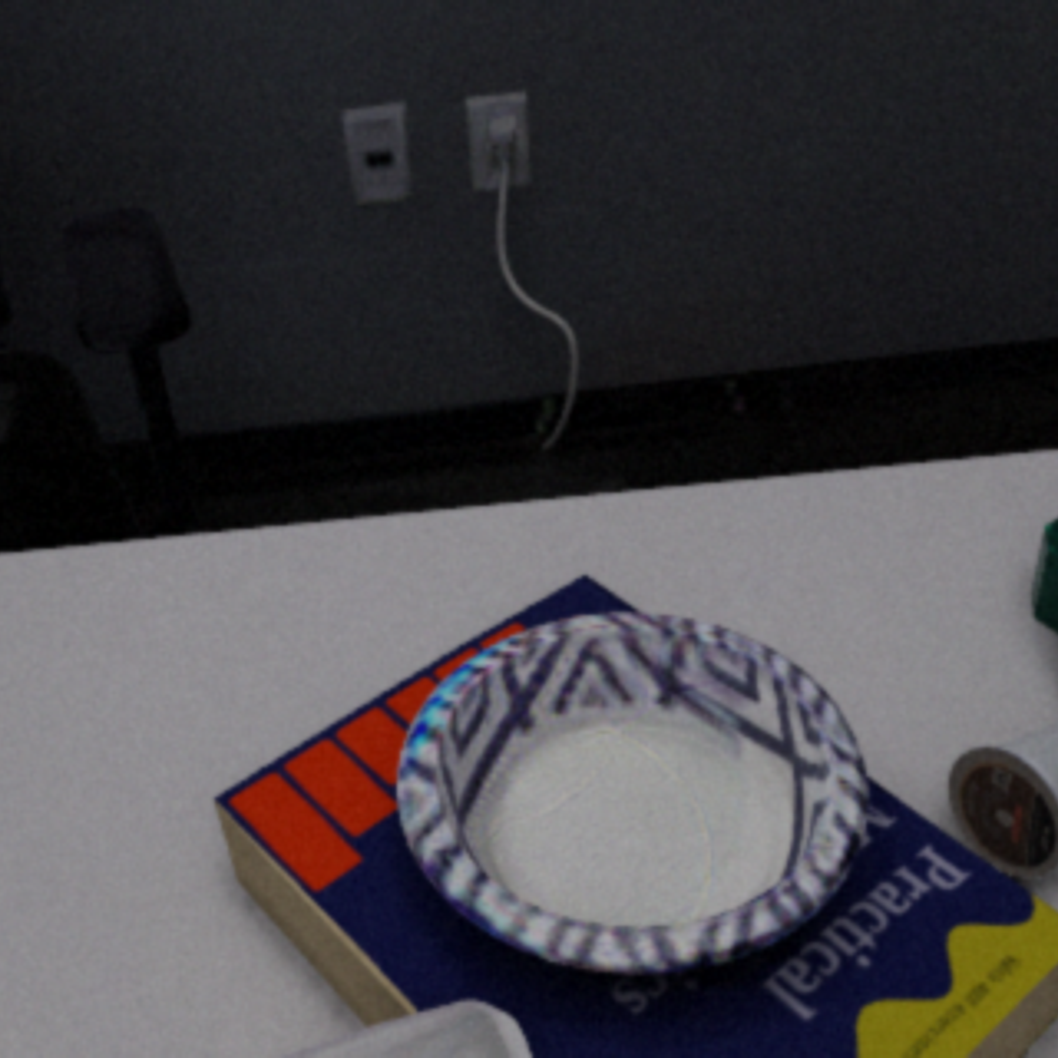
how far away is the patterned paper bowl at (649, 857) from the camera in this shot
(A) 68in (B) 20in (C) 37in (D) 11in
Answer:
B
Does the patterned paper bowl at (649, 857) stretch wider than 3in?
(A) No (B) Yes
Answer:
B
